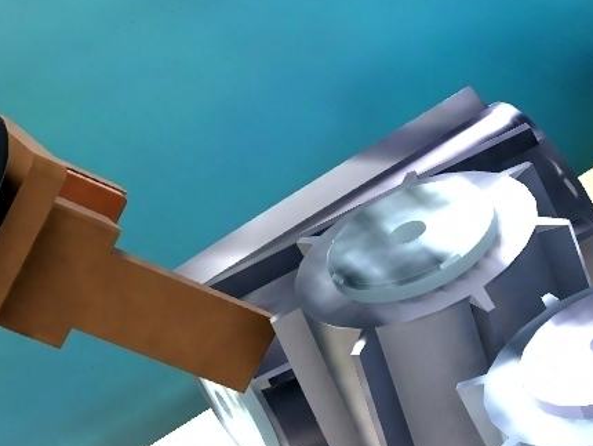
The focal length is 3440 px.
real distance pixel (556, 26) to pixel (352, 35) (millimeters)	54
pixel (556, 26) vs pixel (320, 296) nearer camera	pixel (320, 296)
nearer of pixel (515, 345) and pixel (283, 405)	pixel (515, 345)
